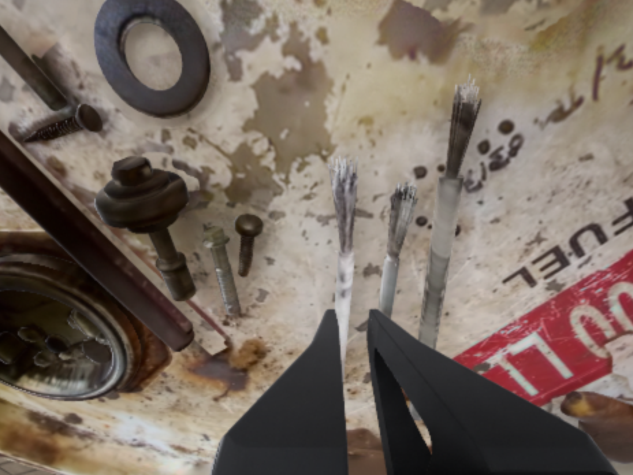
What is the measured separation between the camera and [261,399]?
0.058 m

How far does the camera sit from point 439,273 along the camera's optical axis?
0.389ft

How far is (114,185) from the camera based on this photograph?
0.093 meters

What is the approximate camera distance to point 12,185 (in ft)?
0.326

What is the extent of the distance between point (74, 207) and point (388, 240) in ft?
0.342

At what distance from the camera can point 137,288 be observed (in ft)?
0.386

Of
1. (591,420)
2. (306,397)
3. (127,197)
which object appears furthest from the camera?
(591,420)

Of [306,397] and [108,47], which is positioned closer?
[306,397]

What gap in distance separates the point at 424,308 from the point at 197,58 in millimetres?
111

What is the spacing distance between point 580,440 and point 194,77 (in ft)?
0.372

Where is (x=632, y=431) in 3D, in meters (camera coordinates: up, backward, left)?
(-0.097, -0.158, -0.156)

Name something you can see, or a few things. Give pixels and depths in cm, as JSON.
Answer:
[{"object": "dark steel washer", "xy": [194, 65], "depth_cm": 9.4}, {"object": "long thin brush", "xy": [447, 210], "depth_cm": 10.9}, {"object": "pin", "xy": [17, 60], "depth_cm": 9.0}]

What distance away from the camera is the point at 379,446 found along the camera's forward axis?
6.78 inches

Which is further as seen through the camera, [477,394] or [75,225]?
[75,225]

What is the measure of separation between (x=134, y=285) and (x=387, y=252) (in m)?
0.091

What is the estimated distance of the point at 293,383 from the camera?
0.064 metres

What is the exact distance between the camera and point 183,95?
97 millimetres

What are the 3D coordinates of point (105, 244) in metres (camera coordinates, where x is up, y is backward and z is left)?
(-0.003, -0.112, 0.072)
